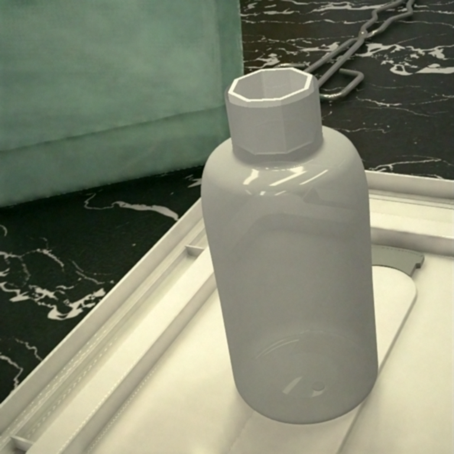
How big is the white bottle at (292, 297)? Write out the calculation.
Real span ≈ 13.1 cm
Endpoints: (274, 68), (303, 424)
Span in the image = √((303 − 274)² + (424 − 68)²) = 357 px
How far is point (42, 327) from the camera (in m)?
0.388
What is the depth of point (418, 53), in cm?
60.9
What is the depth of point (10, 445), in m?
0.315
